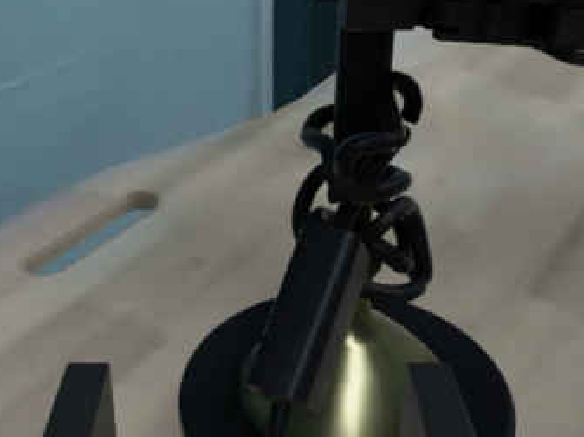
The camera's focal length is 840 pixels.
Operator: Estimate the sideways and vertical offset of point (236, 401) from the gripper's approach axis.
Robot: 0.7 cm to the left, 12.5 cm down.
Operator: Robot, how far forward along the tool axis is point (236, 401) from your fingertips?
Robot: Approx. 14.0 cm.
